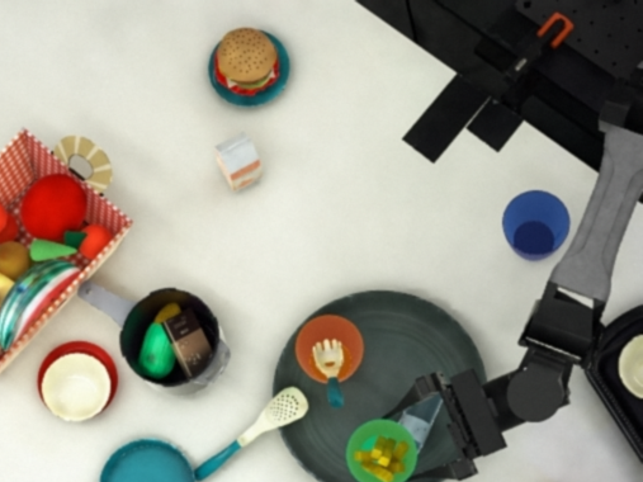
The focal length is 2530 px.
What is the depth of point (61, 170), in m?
2.985
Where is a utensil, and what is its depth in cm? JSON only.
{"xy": [337, 355], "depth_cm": 296.5}
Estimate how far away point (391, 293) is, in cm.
296.3
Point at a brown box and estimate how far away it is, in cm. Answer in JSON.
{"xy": [189, 339], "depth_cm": 296.7}
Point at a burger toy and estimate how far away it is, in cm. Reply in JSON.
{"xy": [236, 55], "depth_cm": 300.9}
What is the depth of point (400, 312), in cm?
298.2
